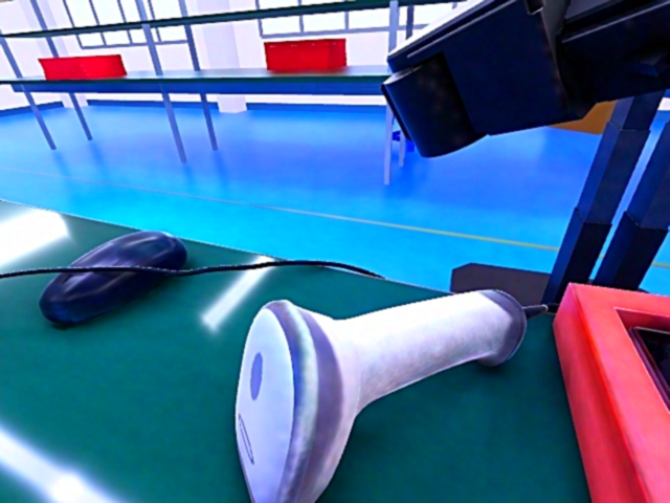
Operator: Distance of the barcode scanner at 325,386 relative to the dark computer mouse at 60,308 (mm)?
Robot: 241 millimeters.
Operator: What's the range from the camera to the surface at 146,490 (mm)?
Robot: 160 millimeters.
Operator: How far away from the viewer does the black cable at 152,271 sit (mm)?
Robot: 261 millimeters.
